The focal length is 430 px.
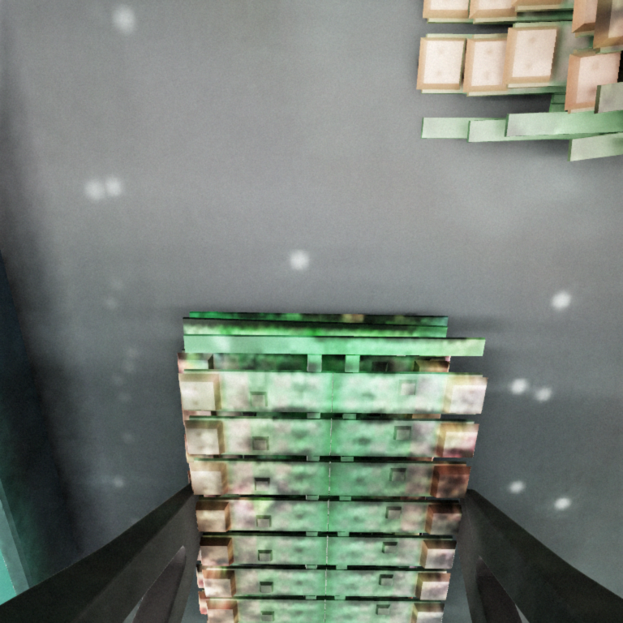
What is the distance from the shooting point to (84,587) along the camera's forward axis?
64 mm

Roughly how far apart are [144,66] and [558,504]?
6.07 inches

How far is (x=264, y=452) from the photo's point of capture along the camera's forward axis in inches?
3.87

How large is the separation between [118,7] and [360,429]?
0.097m

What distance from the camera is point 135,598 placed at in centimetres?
7.4

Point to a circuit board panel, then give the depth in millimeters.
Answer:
(253, 431), 96 millimeters

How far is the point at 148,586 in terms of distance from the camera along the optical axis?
7.9cm

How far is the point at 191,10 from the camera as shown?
3.15 inches

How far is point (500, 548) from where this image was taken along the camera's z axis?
0.081 meters

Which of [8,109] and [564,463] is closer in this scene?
[8,109]

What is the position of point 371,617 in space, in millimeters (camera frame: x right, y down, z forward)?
(17, 86, 120)

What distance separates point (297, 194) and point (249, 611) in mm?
113

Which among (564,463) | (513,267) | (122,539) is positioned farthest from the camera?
(564,463)

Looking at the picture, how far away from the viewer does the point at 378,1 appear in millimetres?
80

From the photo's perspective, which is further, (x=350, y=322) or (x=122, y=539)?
(x=350, y=322)

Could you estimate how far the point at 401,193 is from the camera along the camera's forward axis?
0.092 m

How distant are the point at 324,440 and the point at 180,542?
0.126 feet

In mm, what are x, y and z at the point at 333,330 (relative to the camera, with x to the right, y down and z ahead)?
(5, 4, 100)
